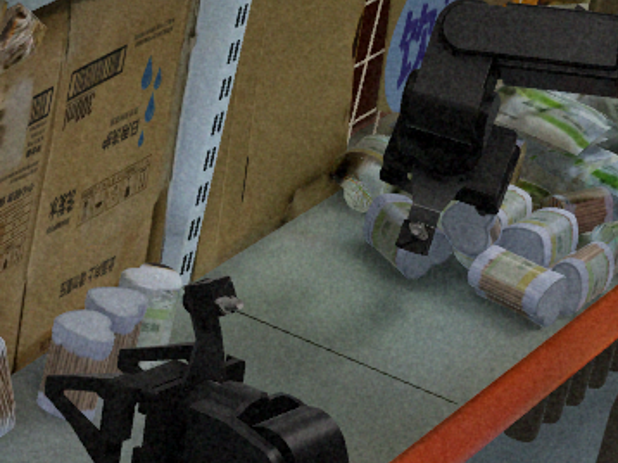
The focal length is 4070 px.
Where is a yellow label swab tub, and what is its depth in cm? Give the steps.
Location: (499, 265)
Endpoints: (497, 302), (519, 256)
Size in the image = √((519 - 497)² + (302 - 256)²) = 51 px
Real size ≈ 4.7 cm
Depth = focal length × real size / size in the image = 4070 × 4.7 / 51 = 375.1 cm
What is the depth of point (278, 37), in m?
3.534
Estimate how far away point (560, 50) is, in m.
3.358
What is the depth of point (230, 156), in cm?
350.8
